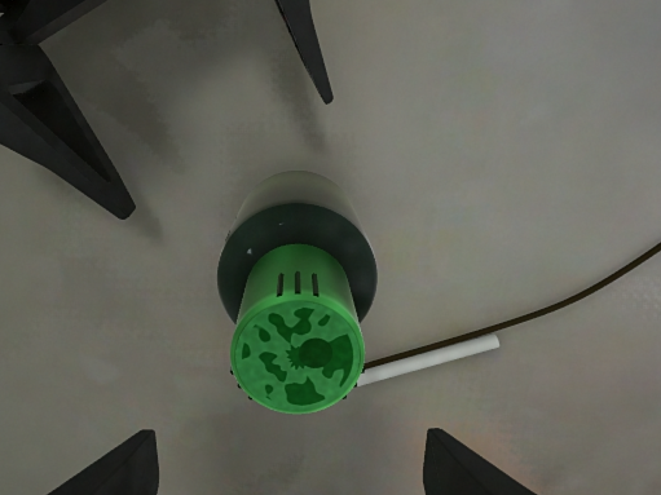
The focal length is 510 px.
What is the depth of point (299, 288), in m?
0.133
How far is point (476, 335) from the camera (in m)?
0.282
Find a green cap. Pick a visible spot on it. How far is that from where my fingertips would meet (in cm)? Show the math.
Where the fingertips would meet: pixel (292, 452), depth ≈ 11.2 cm
Green cap: pixel (295, 313), depth ≈ 13.2 cm
Ahead = object depth − fingertip depth = 13.2 − 11.2 = 2.0 cm
Right of the fingertips ≈ 0.0 cm
Down from the fingertips ≈ -2.8 cm
Total distance = √(ahead² + right² + down²) = √(2.0² + 0.0² + (-2.8)²) = 3.4 cm
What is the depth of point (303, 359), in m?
0.137
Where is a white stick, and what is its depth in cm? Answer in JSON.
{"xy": [449, 354], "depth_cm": 28.1}
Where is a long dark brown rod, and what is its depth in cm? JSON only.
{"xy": [587, 291], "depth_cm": 27.7}
